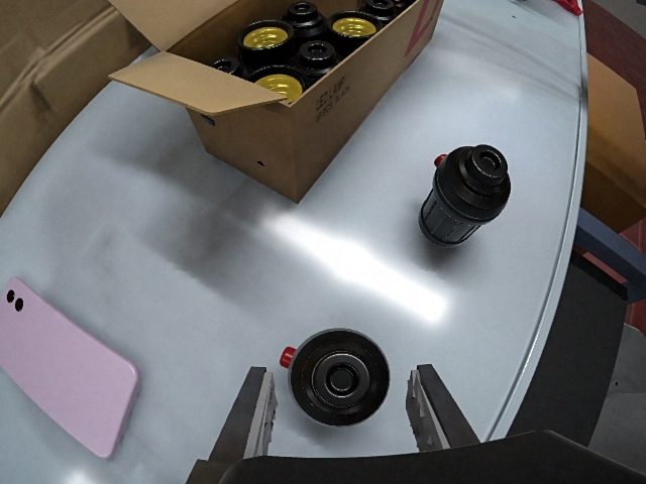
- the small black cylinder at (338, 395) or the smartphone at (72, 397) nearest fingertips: small black cylinder
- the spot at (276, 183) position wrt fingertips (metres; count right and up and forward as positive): -0.033, 0.052, 0.115
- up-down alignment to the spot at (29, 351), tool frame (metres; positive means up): -0.043
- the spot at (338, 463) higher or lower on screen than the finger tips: lower
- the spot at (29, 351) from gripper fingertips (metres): 0.211
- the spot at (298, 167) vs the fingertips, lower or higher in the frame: higher
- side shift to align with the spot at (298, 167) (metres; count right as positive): -0.018
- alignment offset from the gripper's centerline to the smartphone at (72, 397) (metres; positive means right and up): -0.155, -0.061
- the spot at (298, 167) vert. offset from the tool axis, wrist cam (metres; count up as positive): 0.061
